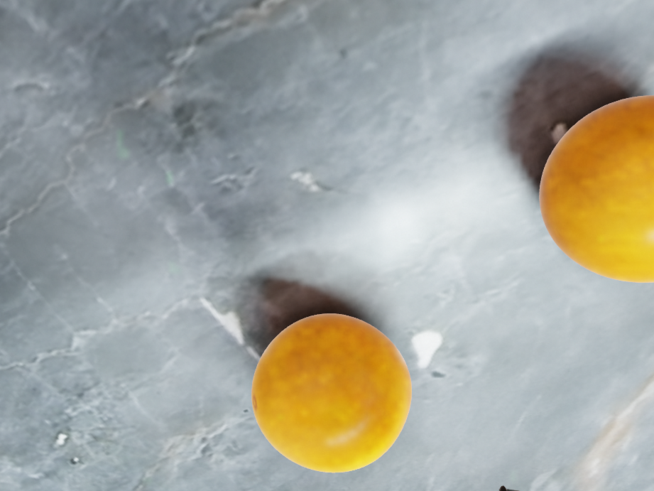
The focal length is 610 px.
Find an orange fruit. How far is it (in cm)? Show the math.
Location: (339, 382)
Edge pixels: (260, 357), (402, 428)
Size in pixels = sqrt((402 - 260)^2 + (428 - 357)^2) = 159 px
True size ≈ 3.2 cm
Distance from the camera = focal length * true size / size in pixels = 610 * 3.2 / 159 = 12.3 cm
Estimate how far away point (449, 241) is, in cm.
13.1
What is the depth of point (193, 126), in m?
0.119
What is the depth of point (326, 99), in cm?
11.6
